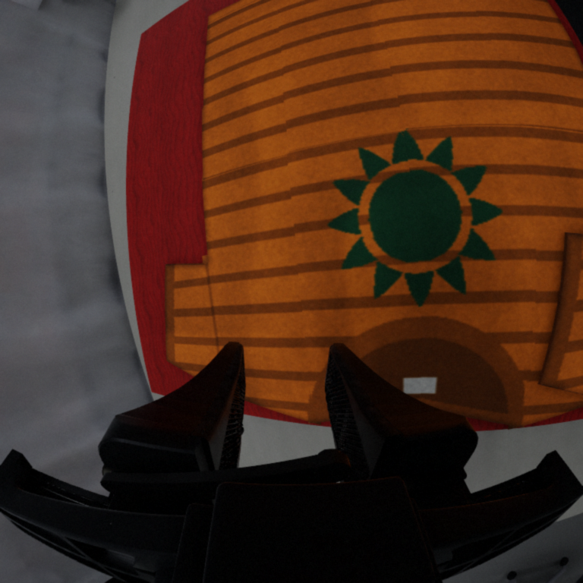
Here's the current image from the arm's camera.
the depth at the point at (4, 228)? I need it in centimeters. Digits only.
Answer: 26.6
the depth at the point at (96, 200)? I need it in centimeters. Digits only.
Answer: 43.0
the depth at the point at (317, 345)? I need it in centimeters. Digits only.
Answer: 20.0
